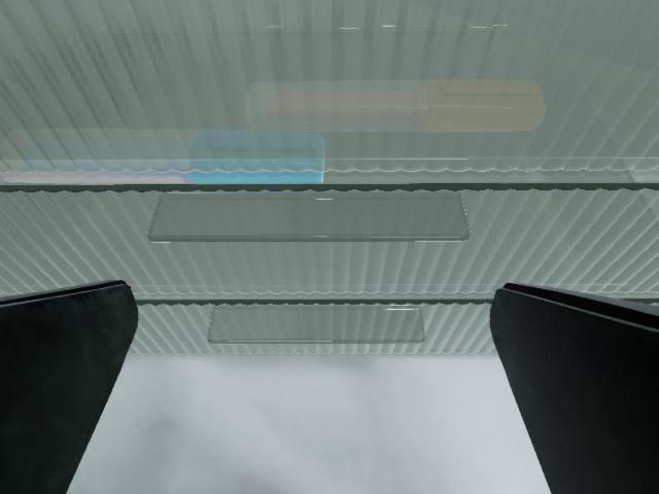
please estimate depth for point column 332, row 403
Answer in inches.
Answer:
6.6
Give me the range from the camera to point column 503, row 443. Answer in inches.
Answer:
6.3
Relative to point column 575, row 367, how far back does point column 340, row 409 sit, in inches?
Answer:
3.7
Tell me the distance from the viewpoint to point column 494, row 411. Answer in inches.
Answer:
6.6
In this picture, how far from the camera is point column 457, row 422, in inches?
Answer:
6.5
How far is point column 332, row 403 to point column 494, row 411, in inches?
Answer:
2.5
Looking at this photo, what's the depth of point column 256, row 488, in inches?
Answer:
6.0
